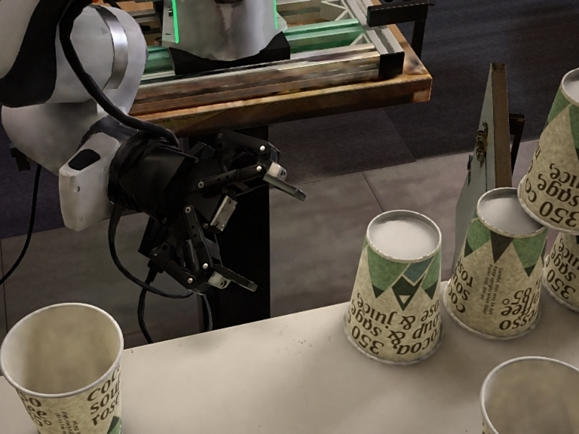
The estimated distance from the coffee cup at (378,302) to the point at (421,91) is 0.67 meters.
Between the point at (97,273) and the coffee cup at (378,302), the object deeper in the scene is the point at (97,273).
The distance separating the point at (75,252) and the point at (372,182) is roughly 0.77 meters.
